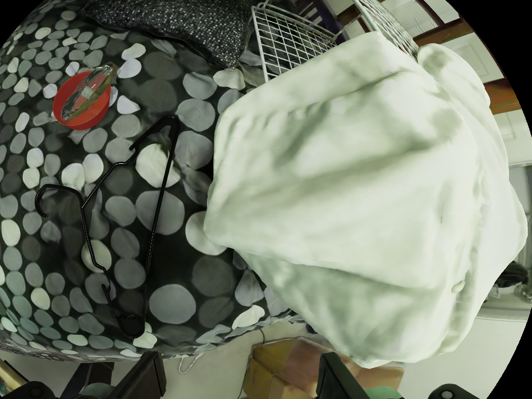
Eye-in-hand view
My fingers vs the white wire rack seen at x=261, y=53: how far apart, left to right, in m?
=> Laterally, the white wire rack seen at x=261, y=53 lies away from the gripper tips by 0.031 meters to the right.
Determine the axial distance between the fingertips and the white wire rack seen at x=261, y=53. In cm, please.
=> Counting only the direction the gripper points, the white wire rack seen at x=261, y=53 is ahead of the jaw tips by 17.3 centimeters.
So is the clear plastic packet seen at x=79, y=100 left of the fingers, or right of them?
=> Relative to my fingers, the clear plastic packet seen at x=79, y=100 is on my left.
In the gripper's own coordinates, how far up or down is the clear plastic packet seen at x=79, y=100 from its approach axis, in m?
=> The up/down offset of the clear plastic packet seen at x=79, y=100 from the tool axis, in the gripper frame, is 0.285 meters up.
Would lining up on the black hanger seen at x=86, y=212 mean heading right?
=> no
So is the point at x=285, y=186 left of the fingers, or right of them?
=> With the gripper as reference, the point at x=285, y=186 sits to the right.
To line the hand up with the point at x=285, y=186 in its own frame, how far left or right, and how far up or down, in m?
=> To center the point at x=285, y=186 on the tool axis, the gripper moves 0.028 meters to the right and 0.092 meters up.
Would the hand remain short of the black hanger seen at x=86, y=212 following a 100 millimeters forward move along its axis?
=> yes
